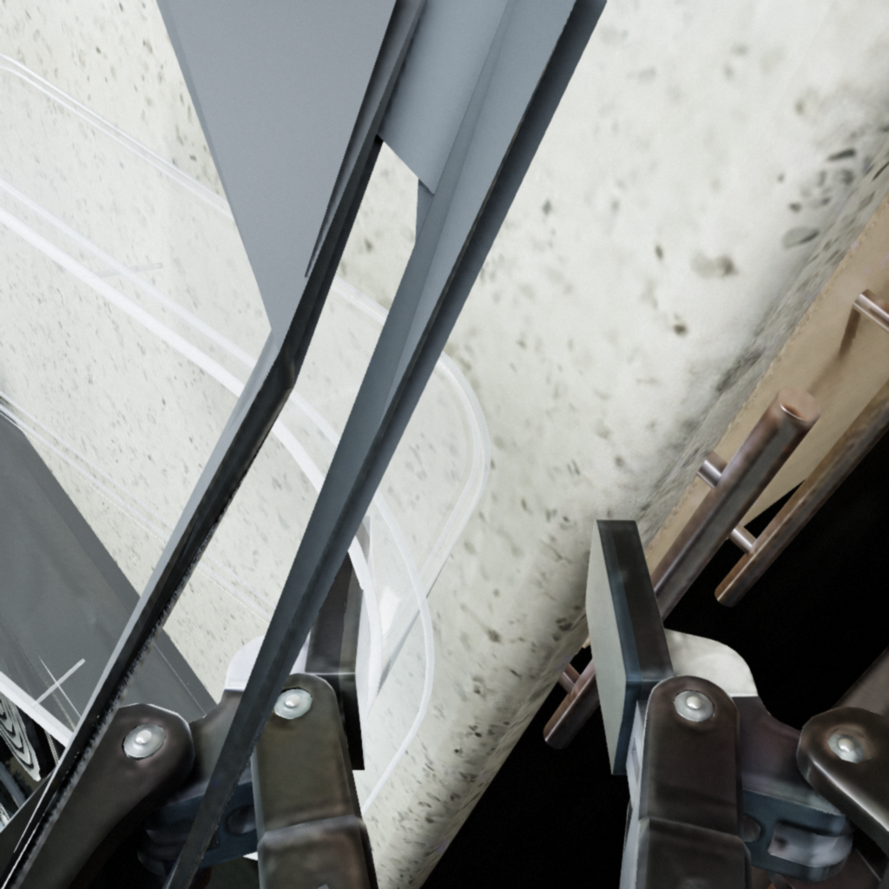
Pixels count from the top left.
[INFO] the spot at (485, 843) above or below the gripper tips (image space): Below.
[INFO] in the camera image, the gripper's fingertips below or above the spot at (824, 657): Above.
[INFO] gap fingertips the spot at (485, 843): 29.1 cm.
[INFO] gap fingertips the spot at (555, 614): 4.9 cm.
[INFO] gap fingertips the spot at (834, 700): 41.3 cm.
